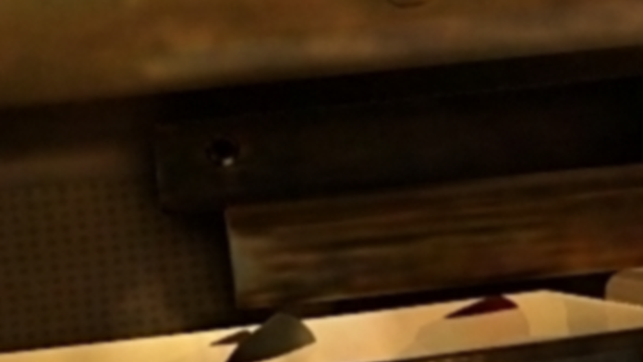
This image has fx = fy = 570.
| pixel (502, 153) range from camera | 14 cm. |
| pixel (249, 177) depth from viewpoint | 12 cm. |
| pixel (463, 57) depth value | 14 cm. |
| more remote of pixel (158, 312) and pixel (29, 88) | Pixel (158, 312). |
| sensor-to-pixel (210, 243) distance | 13 cm. |
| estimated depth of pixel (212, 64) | 11 cm. |
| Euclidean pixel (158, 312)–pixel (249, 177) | 4 cm. |
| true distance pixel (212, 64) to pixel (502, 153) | 7 cm. |
